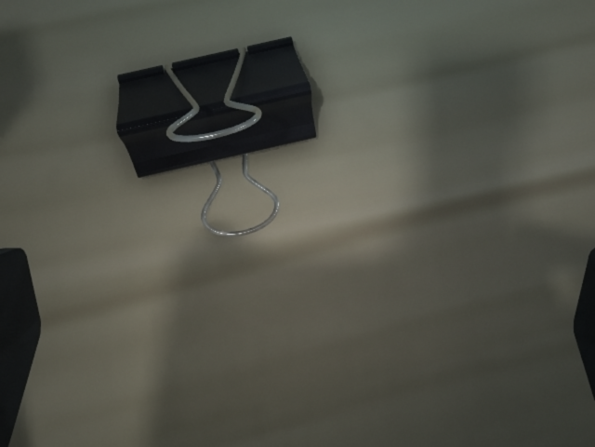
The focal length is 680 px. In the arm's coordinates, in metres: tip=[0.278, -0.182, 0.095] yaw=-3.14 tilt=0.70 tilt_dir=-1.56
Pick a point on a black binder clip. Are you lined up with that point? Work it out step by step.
Black binder clip: pixel (161, 101)
Going straight down, the gripper lands at: (305, 325)
Error right in the image ≈ -0.037 m
Error up in the image ≈ 0.057 m
Image right, in the arm's axes = (cos(yaw), sin(yaw)) = (cos(-3.14), sin(-3.14)) = (-1.000, -0.002)
Image up, in the arm's axes = (-sin(yaw), cos(yaw)) = (0.002, -1.000)
Move = error right · image right + error up · image up = -0.037 · (-1.000, -0.002) + 0.057 · (0.002, -1.000) = (0.037, -0.057) m
Target = tip + move = (0.278, -0.182) + (0.037, -0.057) = (0.315, -0.239) m
Distance to move = √(0.037² + (-0.057)²) = 0.068 m
Lined up (within 0.02 m)? 0.068 ≥ 0.02, so no
